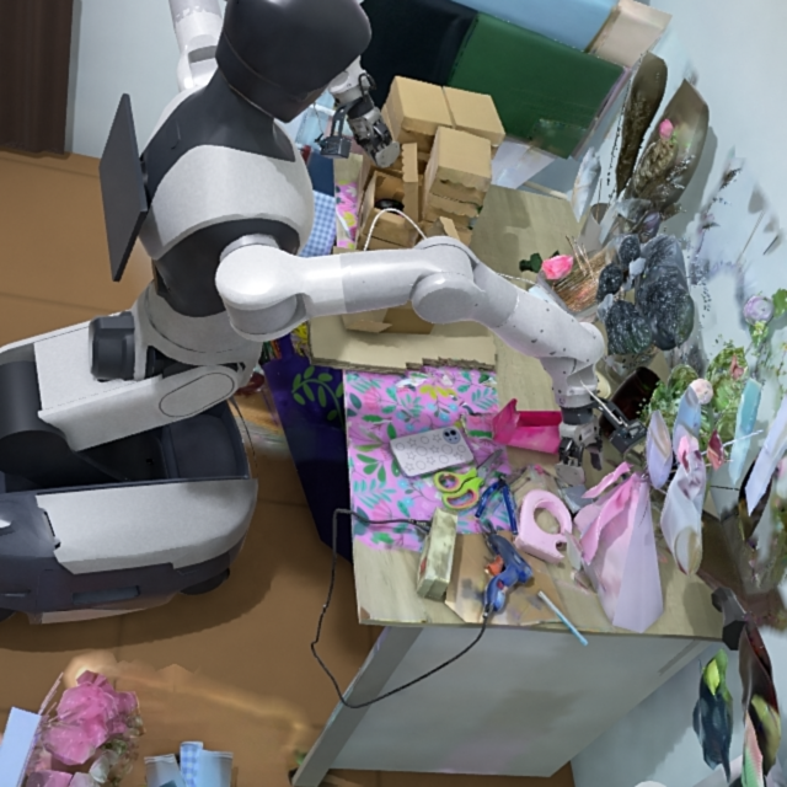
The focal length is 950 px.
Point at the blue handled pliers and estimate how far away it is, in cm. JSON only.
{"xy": [503, 483], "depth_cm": 176.5}
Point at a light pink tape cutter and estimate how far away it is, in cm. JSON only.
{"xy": [541, 544], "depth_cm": 167.7}
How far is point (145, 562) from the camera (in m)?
1.973
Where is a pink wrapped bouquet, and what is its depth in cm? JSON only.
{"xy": [635, 578], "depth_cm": 163.3}
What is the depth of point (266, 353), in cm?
262.1
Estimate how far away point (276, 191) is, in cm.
150.3
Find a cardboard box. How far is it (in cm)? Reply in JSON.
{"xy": [411, 196], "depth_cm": 192.1}
